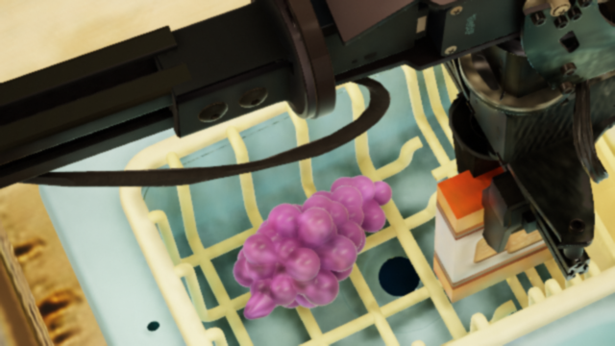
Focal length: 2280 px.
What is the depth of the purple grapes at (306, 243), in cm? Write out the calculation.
True span ≈ 6.8 cm
Edges: (257, 318), (351, 177)
Apparent span = sqrt((351 - 257)^2 + (318 - 177)^2) = 169 px
Depth = focal length * true span / apparent span = 2280 * 6.8 / 169 = 91.7 cm
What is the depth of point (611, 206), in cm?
86.3
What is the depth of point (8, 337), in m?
0.937
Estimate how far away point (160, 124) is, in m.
0.652
